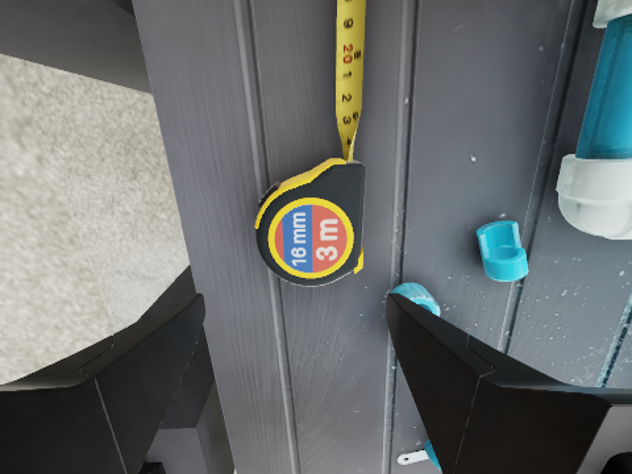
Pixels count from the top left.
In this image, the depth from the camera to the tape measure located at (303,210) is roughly 133 mm.
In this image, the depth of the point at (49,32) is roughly 185 mm.
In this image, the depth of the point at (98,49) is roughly 224 mm.
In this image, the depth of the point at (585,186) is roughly 139 mm.
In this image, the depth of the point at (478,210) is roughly 171 mm.
